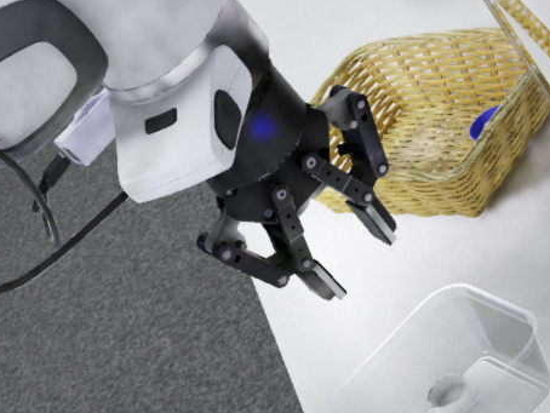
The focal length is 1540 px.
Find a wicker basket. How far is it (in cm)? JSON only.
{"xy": [408, 188], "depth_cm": 115.7}
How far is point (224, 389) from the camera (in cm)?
292.3
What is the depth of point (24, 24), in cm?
77.5
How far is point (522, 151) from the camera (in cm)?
117.4
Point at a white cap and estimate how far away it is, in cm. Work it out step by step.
Location: (447, 389)
Edges: (432, 407), (469, 383)
Span in pixels = √((469 − 432)² + (407 − 383)²) = 44 px
Physical span ≈ 2.9 cm
Depth = focal length × physical span / span in pixels = 1540 × 2.9 / 44 = 101.5 cm
